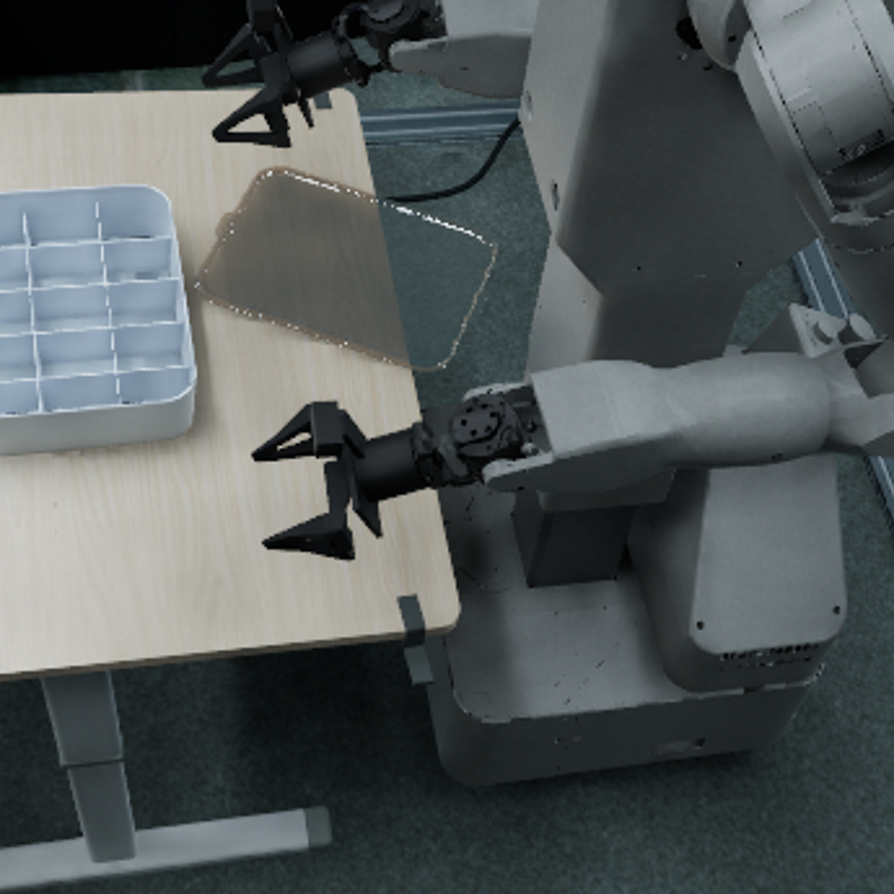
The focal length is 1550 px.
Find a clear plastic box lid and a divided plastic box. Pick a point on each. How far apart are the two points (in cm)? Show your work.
Clear plastic box lid: at (304, 260), depth ≈ 180.5 cm
Divided plastic box: at (68, 283), depth ≈ 173.1 cm
Difference in the image plane ≈ 25.5 cm
Depth difference = 180.5 − 173.1 = 7.4 cm
Straight-line distance = √(difference in the image plane² + depth difference²) = √(25.5² + 7.4²) = 26.6 cm
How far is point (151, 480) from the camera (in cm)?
161.7
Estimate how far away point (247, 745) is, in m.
2.123
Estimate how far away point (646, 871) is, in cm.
211.2
